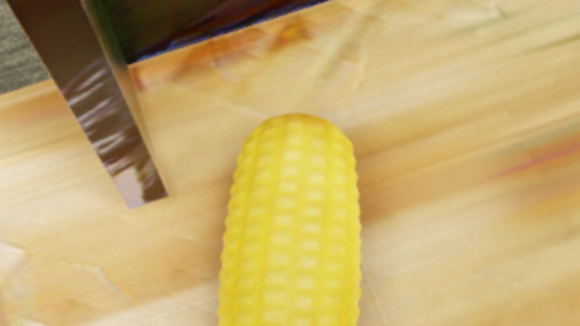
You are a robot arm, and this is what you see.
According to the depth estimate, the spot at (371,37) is 0.274 m from the camera.
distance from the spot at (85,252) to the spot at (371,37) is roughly 0.107 m
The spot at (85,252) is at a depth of 0.250 m.
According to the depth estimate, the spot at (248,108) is 0.266 m from the camera.
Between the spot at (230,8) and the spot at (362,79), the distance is 0.045 m.
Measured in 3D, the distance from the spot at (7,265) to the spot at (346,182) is 0.099 m.
